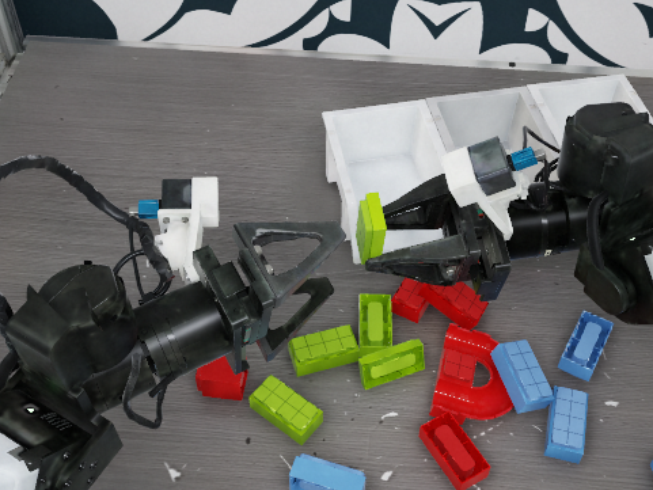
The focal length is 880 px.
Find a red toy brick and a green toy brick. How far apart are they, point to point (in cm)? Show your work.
Red toy brick: pixel (456, 458), depth: about 78.3 cm
Green toy brick: pixel (379, 329), depth: about 87.3 cm
Difference across the image: about 12.0 cm
Depth difference = 87.3 - 78.3 = 9.0 cm
Total distance = sqrt(difference across the image^2 + depth difference^2) = sqrt(12.0^2 + 9.0^2) = 15.0 cm
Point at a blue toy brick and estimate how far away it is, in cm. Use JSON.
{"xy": [583, 356], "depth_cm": 85.2}
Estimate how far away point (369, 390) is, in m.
0.854
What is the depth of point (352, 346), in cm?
85.8
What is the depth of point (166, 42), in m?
1.243
